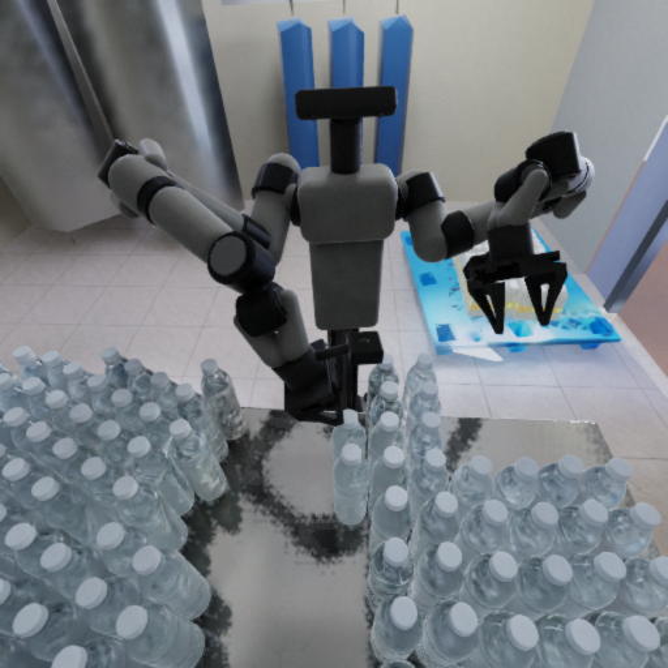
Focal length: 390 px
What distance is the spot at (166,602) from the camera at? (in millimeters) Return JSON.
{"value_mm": 499}

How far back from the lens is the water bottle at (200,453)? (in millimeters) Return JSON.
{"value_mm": 613}

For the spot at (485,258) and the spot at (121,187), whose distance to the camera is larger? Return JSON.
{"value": "spot at (485,258)"}

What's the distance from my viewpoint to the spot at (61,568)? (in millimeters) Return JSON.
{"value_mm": 464}

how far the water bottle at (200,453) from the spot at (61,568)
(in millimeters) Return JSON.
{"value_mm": 209}

